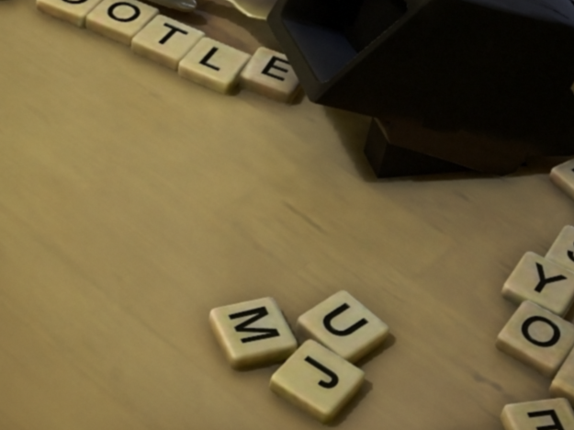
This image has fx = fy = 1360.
**Guess how far the black block at (x=388, y=16) is from the lens. No need to be exact.**
16 inches

**Estimate the distance from the camera to pixel (x=36, y=361). No need to be exact.**
14 inches

**Can you measure pixel (x=264, y=233) to the black block at (x=388, y=16)? No need to be exact.**
3 inches

**Camera distance of pixel (x=59, y=379)? No need to be exact.**
14 inches

**Where along the depth axis is pixel (x=186, y=353), counting from the camera? No need to be exact.**
14 inches

**Estimate the camera's range to pixel (x=529, y=39). No need to be exact.**
16 inches

**How far away from the viewer does pixel (x=20, y=204) sit? No need to be exact.**
16 inches

